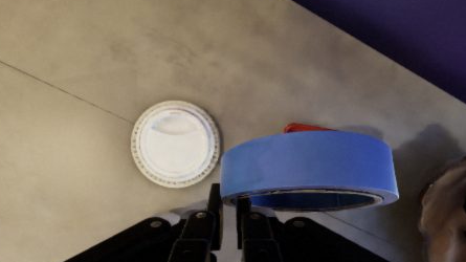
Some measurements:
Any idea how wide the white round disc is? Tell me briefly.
That'd be about 4.1 in.
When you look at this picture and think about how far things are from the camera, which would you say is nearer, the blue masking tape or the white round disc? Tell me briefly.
It's the blue masking tape.
